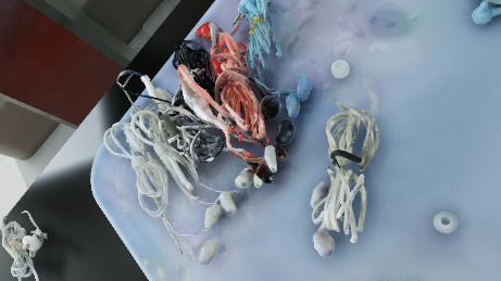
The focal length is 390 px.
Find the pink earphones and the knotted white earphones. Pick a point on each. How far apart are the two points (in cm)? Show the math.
Pink earphones: at (224, 72), depth ≈ 24.8 cm
Knotted white earphones: at (14, 241), depth ≈ 32.1 cm
Gap across the image ≈ 21.2 cm
Depth gap = 32.1 - 24.8 = 7.3 cm
Straight-line distance = √(gap across the image² + depth gap²) = √(21.2² + 7.3²) = 22.4 cm
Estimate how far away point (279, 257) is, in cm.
23.1
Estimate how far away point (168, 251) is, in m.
0.269
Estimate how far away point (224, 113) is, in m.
0.235
